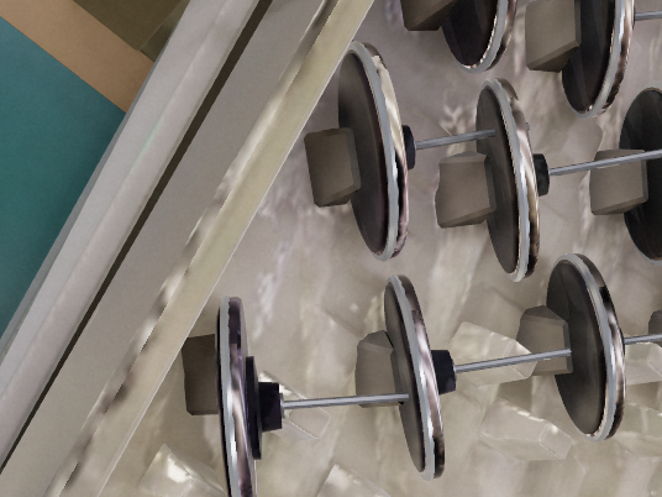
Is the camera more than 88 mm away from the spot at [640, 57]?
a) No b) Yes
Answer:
b
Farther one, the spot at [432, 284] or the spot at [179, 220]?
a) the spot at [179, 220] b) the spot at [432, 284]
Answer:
b
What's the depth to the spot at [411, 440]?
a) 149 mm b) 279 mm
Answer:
a
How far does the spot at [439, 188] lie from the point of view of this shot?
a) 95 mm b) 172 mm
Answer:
b
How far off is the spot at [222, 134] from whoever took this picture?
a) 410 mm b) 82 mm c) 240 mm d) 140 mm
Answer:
d
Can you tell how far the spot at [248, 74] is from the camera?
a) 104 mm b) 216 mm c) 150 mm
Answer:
c
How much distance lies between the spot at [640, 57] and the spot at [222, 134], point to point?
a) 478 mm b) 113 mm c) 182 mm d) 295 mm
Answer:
b
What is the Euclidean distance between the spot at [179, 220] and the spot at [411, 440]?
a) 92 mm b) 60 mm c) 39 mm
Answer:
b
